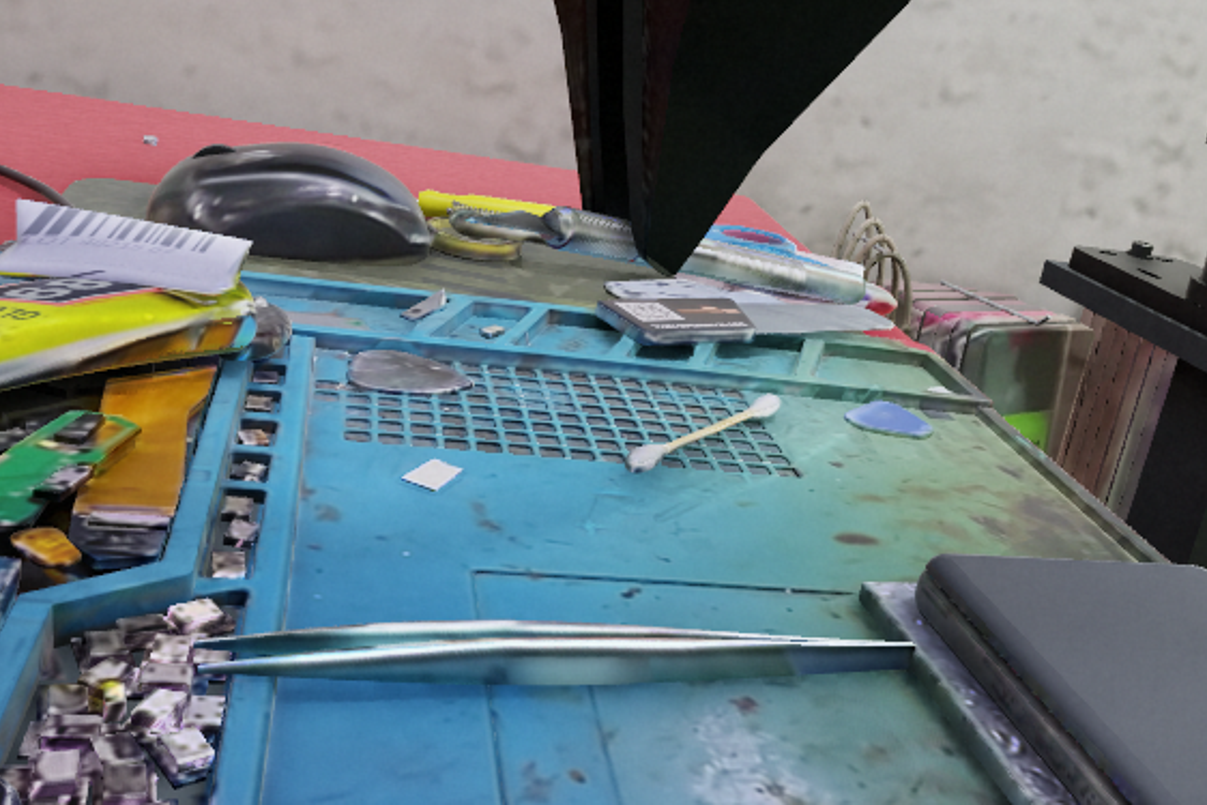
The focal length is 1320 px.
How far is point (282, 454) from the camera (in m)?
0.289
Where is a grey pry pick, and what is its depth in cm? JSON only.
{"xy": [387, 370], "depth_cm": 35.5}
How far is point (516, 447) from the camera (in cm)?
32.8
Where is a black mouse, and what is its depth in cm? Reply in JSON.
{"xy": [260, 202], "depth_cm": 44.1}
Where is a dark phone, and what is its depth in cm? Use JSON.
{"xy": [1070, 754], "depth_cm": 21.8}
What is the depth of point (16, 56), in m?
0.654
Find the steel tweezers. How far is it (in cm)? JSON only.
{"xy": [630, 657], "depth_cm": 23.2}
